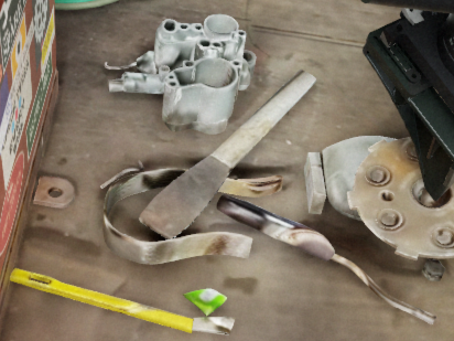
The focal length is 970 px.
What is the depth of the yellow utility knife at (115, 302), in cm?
67.9
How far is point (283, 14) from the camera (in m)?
0.939
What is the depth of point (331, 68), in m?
0.899
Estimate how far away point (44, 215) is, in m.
0.731
